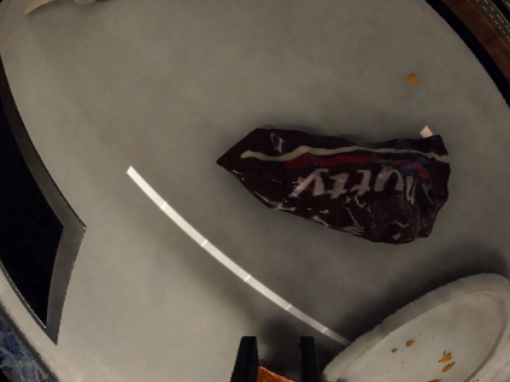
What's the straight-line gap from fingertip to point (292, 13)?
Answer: approx 147 mm
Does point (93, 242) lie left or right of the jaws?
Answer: That's left.
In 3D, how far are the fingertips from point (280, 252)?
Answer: That's about 48 mm.
